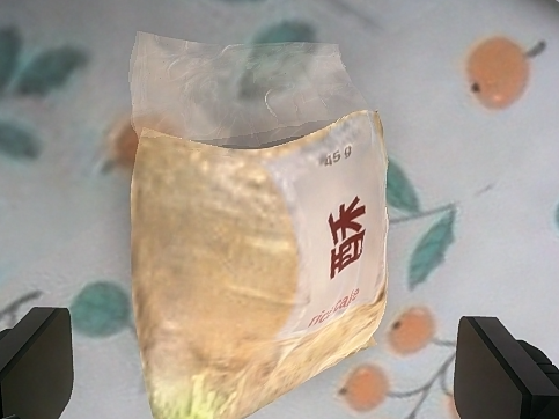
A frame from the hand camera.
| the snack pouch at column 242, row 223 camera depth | 16 cm |
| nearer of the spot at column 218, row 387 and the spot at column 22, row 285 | the spot at column 218, row 387 |
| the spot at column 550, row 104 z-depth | 24 cm |
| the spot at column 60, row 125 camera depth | 22 cm |
